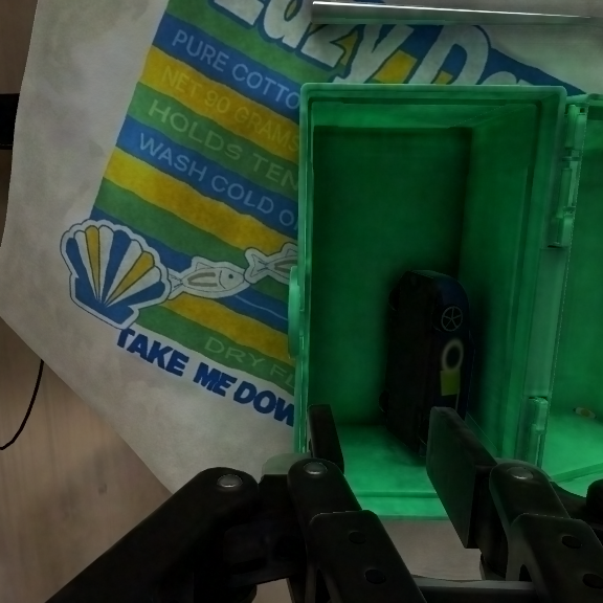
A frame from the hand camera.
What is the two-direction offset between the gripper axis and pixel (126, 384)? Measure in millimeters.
left 99 millimetres and down 15 millimetres
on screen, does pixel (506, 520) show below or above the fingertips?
below
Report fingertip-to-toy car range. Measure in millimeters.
50 millimetres
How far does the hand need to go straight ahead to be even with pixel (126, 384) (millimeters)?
79 millimetres
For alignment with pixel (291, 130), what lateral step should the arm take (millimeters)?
left 25 millimetres
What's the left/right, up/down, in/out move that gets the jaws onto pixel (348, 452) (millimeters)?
left 2 millimetres, down 32 millimetres and forward 48 millimetres
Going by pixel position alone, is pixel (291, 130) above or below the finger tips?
above
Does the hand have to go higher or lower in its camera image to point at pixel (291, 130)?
up
